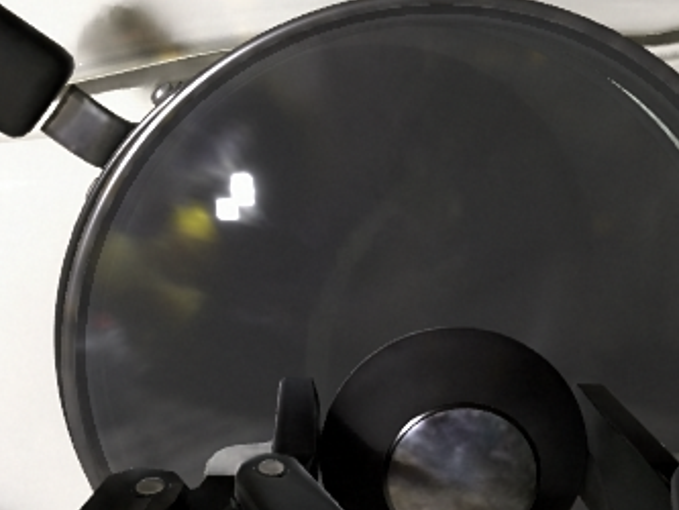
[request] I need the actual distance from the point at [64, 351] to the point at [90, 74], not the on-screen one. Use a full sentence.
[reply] A straight line from the point at [64, 351] to the point at [90, 74] would be 16.5 cm long.
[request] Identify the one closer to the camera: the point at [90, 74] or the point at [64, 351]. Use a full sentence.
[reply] Depth-wise, of the point at [90, 74] and the point at [64, 351], the nearer is the point at [64, 351].
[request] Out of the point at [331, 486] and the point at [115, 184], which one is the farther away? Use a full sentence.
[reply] Looking at the point at [331, 486] and the point at [115, 184], the one further back is the point at [115, 184].
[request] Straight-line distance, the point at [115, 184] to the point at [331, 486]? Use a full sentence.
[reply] The estimated distance from the point at [331, 486] to the point at [115, 184] is 8.7 cm.
